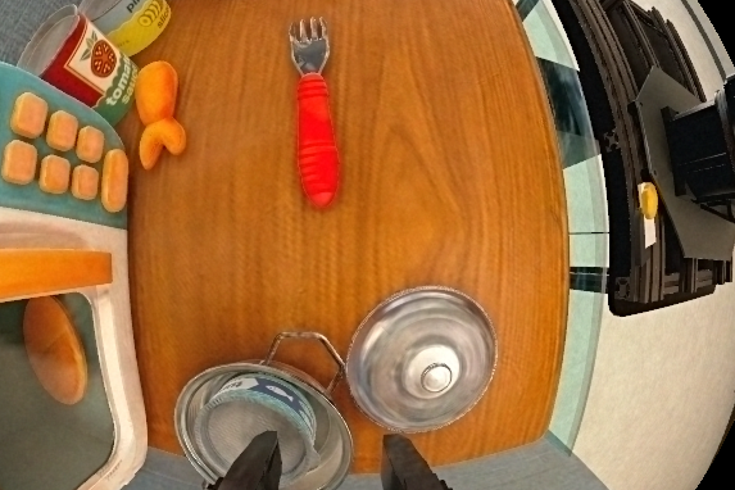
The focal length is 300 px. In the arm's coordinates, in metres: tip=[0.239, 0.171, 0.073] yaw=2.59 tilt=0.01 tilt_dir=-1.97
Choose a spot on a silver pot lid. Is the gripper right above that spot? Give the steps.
Silver pot lid: pixel (393, 368)
Going straight down, the gripper lands at: (332, 420)
Error right in the picture ≈ 0.033 m
Error up in the picture ≈ 0.040 m
Picture right, in the arm's axes = (cos(yaw), sin(yaw)) = (cos(2.59), sin(2.59)) = (-0.852, 0.524)
Picture up, in the arm's axes = (-sin(yaw), cos(yaw)) = (-0.524, -0.852)
Move = error right × picture right + error up × picture up = 0.033 × (-0.852, 0.524) + 0.040 × (-0.524, -0.852) = (-0.049, -0.017) m
New position = tip + move = (0.239, 0.171) + (-0.049, -0.017) = (0.190, 0.154) m
Length of the move = √((-0.049)² + (-0.017)²) = 0.052 m
Lined up (within 0.02 m)? 0.052 ≥ 0.02, so no
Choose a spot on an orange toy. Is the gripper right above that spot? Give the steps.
Orange toy: pixel (158, 122)
Going straight down, the gripper lands at: (332, 420)
Error right in the picture ≈ -0.113 m
Error up in the picture ≈ 0.183 m
Picture right, in the arm's axes = (cos(yaw), sin(yaw)) = (cos(2.59), sin(2.59)) = (-0.852, 0.524)
Picture up, in the arm's axes = (-sin(yaw), cos(yaw)) = (-0.524, -0.852)
Move = error right × picture right + error up × picture up = -0.113 × (-0.852, 0.524) + 0.183 × (-0.524, -0.852) = (0.000, -0.215) m
New position = tip + move = (0.239, 0.171) + (0.000, -0.215) = (0.239, -0.044) m
Length of the move = √(0.000² + (-0.215)²) = 0.215 m
Lined up (within 0.02 m)? 0.215 ≥ 0.02, so no
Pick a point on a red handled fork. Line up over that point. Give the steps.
Red handled fork: pixel (314, 54)
Going straight down, the gripper lands at: (332, 420)
Error right in the picture ≈ -0.012 m
Error up in the picture ≈ 0.228 m
Picture right, in the arm's axes = (cos(yaw), sin(yaw)) = (cos(2.59), sin(2.59)) = (-0.852, 0.524)
Picture up, in the arm's axes = (-sin(yaw), cos(yaw)) = (-0.524, -0.852)
Move = error right × picture right + error up × picture up = -0.012 × (-0.852, 0.524) + 0.228 × (-0.524, -0.852) = (-0.109, -0.201) m
New position = tip + move = (0.239, 0.171) + (-0.109, -0.201) = (0.130, -0.030) m
Length of the move = √((-0.109)² + (-0.201)²) = 0.229 m
Lined up before the move (within 0.02 m)? 0.229 ≥ 0.02, so no
